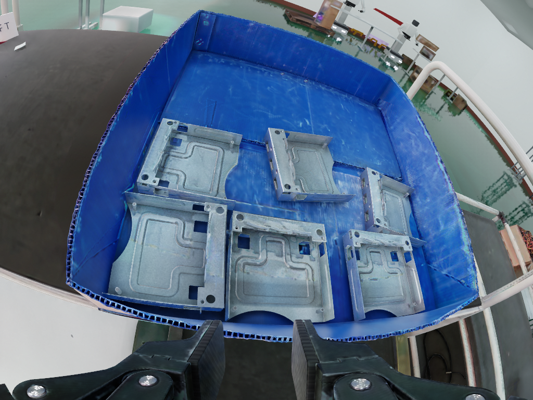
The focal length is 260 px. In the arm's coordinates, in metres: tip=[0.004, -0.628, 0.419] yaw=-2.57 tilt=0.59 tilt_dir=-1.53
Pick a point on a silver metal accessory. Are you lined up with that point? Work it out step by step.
Silver metal accessory: at (378, 272)
Spot straight below the gripper: (192, 359)
Error right in the picture ≈ 0.213 m
Error up in the picture ≈ 0.106 m
Picture right, in the arm's axes = (cos(yaw), sin(yaw)) = (cos(-2.57), sin(-2.57)) = (-0.841, -0.541)
Picture up, in the arm's axes = (-sin(yaw), cos(yaw)) = (0.541, -0.841)
Move = error right · picture right + error up · picture up = 0.213 · (-0.841, -0.541) + 0.106 · (0.541, -0.841) = (-0.122, -0.204) m
Goal = tip + move = (0.004, -0.628) + (-0.122, -0.204) = (-0.118, -0.832) m
Distance to move = √((-0.122)² + (-0.204)²) = 0.238 m
Lined up (within 0.02 m)? 0.238 ≥ 0.02, so no
